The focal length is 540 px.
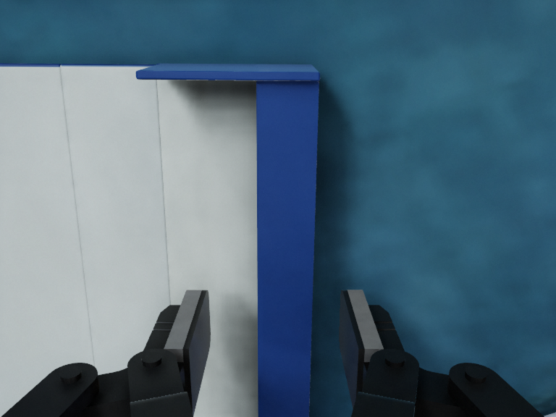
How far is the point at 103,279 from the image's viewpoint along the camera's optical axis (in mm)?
198

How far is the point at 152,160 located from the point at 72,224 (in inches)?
1.49

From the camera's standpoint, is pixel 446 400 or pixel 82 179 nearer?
pixel 446 400

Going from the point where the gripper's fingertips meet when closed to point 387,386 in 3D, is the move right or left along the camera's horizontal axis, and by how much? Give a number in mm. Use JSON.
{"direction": "right", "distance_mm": 27}

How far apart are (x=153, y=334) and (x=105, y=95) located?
7.9cm

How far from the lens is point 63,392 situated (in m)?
0.12

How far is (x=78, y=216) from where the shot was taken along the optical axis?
0.19 m

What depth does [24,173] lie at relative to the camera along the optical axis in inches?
7.30

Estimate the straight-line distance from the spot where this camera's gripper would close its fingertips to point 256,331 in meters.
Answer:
0.03

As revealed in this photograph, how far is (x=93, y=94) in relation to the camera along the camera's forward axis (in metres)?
0.18

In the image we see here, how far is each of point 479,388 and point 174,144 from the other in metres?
0.12

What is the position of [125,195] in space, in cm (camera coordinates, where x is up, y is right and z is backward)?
(0.5, -5.3, -18.8)

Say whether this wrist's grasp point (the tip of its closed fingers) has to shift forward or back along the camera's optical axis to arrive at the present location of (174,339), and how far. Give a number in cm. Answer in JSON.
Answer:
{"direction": "back", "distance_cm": 3.0}

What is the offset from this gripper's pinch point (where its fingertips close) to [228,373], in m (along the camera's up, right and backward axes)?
(-0.027, -0.018, -0.034)

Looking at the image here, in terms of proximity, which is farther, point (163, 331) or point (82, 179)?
point (82, 179)

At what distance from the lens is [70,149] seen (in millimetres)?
183

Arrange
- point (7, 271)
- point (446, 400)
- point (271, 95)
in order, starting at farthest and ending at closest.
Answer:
1. point (7, 271)
2. point (271, 95)
3. point (446, 400)

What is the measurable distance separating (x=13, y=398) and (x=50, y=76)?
5.05 inches

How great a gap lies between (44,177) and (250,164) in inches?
2.79

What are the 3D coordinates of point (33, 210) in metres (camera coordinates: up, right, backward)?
(-0.001, -0.086, -0.190)

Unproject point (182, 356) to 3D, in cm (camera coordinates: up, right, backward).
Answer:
(-3.9, -2.5, -14.3)

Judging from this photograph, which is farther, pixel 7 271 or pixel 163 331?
pixel 7 271

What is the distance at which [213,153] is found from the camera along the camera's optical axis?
18.3 centimetres

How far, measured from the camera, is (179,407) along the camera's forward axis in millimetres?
112

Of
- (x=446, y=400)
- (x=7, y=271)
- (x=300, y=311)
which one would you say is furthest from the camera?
(x=7, y=271)

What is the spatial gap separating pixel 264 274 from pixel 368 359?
0.04 metres

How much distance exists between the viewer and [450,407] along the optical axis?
0.419 feet
